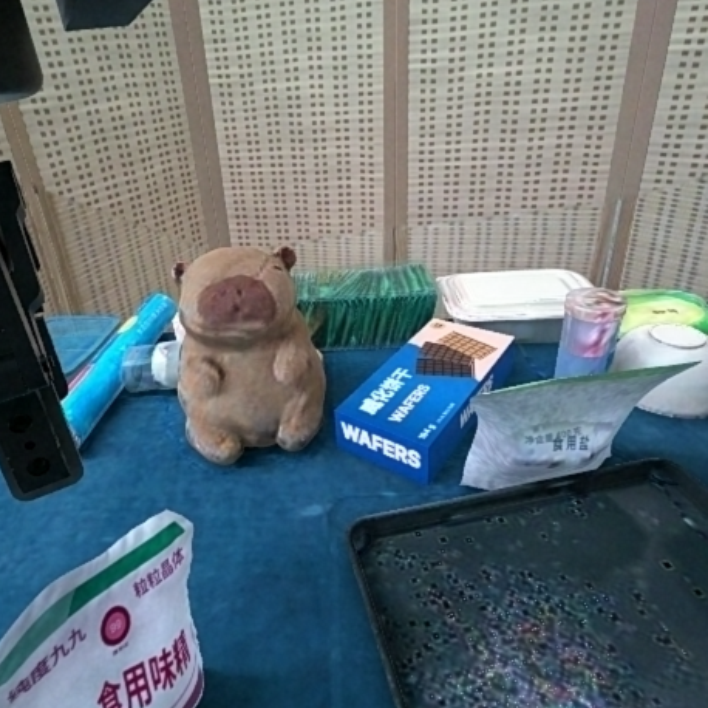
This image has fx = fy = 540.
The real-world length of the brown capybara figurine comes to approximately 190 millimetres.
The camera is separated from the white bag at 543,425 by 406 millimetres.
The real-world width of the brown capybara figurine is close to 129 millimetres.
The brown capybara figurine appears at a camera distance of 495 millimetres.
